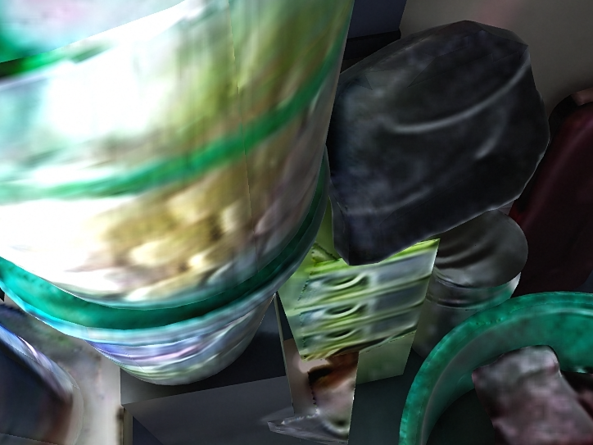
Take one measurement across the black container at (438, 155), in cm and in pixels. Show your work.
True size ≈ 9.4 cm
Opposite edges: (385, 45), (465, 222)
Size in the image = √((465 - 385)² + (222 - 45)²) = 194 px
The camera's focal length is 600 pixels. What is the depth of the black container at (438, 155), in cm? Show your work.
Depth = focal length · true size / size in the image = 600 · 9.4 / 194 = 29.1 cm
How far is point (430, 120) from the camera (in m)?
0.272
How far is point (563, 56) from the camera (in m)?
0.358
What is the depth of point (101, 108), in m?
0.087
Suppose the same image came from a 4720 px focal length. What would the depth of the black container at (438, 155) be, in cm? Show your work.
Depth = focal length · true size / size in the image = 4720 · 9.4 / 194 = 228.7 cm
